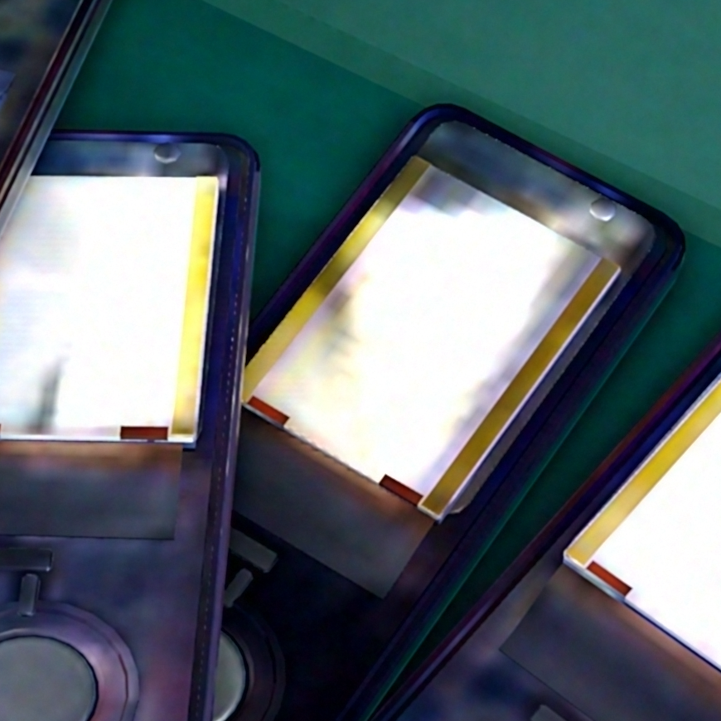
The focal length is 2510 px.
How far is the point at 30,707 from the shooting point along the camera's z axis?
0.991 feet

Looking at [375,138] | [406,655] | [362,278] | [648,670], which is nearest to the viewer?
[648,670]

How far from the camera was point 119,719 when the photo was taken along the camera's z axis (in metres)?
0.301

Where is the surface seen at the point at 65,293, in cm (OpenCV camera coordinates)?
(-4.0, -0.9, 34.2)

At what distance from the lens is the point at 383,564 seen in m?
0.337

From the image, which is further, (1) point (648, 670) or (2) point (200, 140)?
(2) point (200, 140)

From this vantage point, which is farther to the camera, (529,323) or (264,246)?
(264,246)

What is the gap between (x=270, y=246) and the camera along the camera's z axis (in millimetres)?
375

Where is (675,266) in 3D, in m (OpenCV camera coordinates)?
(0.045, -0.013, 0.361)

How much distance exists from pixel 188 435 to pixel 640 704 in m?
0.067

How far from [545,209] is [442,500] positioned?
5.1 cm

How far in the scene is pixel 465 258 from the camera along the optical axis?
357mm

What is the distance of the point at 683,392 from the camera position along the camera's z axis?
336 mm

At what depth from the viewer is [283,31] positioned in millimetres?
394

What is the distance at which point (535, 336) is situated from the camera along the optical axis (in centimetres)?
35.1

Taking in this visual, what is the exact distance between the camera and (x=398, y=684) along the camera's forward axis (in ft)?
1.115

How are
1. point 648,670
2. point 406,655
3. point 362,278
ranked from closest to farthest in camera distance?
point 648,670 < point 406,655 < point 362,278

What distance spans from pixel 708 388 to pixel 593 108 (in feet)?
0.221

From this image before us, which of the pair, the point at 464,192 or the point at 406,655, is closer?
the point at 406,655

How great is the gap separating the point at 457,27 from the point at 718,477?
10.3 centimetres

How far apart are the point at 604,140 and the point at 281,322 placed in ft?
0.209

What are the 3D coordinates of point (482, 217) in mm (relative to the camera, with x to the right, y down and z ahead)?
(18, -21, 361)

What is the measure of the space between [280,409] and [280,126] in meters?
0.059
